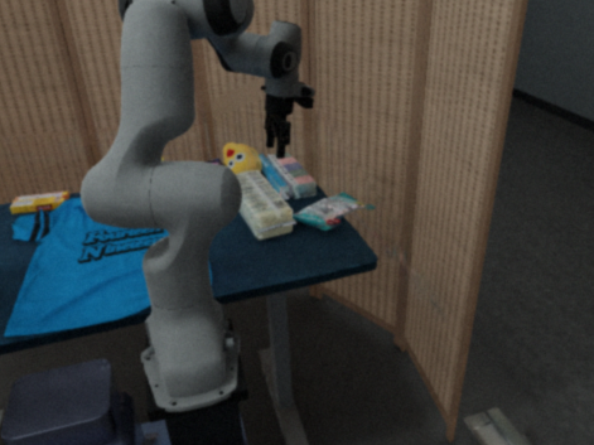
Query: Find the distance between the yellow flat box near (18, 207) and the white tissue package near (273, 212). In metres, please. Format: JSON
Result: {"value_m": 0.78}
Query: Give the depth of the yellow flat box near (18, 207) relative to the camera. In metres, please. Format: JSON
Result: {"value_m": 1.59}
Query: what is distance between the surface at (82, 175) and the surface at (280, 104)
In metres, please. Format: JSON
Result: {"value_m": 1.39}
